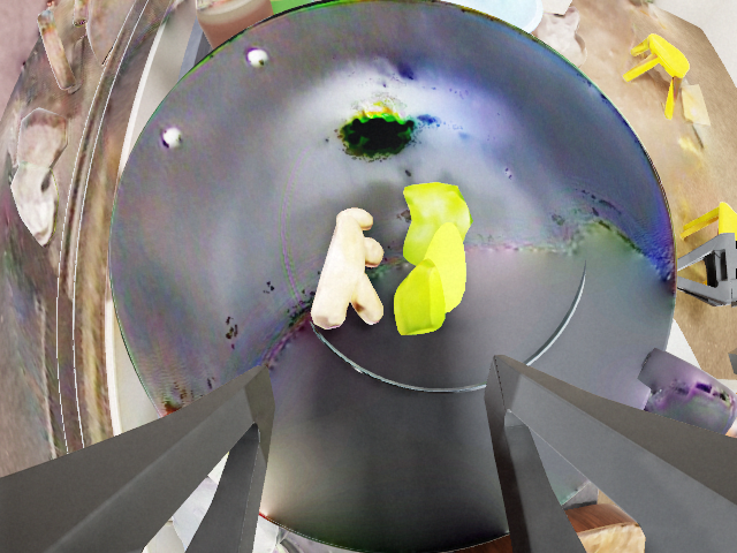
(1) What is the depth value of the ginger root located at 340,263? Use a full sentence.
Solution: Relative to the camera, the ginger root located at 340,263 sits at a depth of 9.4in.
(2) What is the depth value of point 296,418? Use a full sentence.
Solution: Relative to the camera, point 296,418 sits at a depth of 8.2in.
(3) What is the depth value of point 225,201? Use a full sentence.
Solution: Relative to the camera, point 225,201 sits at a depth of 9.4in.
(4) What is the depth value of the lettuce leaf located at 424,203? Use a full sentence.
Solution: Relative to the camera, the lettuce leaf located at 424,203 sits at a depth of 10.9in.
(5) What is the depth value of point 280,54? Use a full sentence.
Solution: Relative to the camera, point 280,54 sits at a depth of 9.1in.
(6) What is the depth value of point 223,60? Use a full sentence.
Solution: Relative to the camera, point 223,60 sits at a depth of 8.3in.
